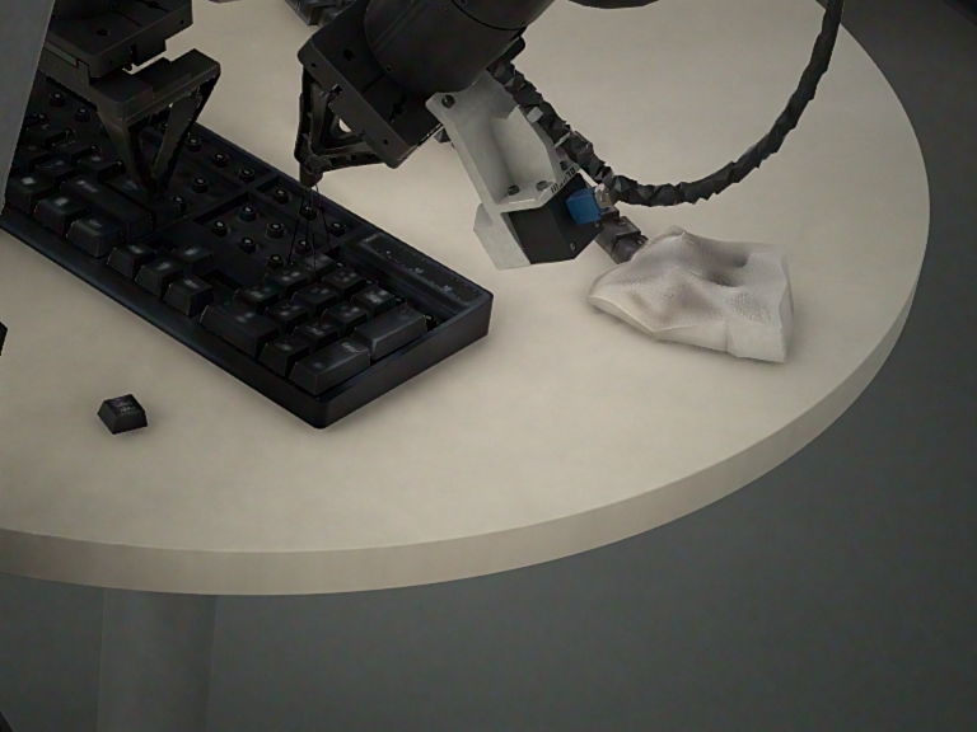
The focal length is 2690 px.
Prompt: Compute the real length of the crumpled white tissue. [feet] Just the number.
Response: 0.3

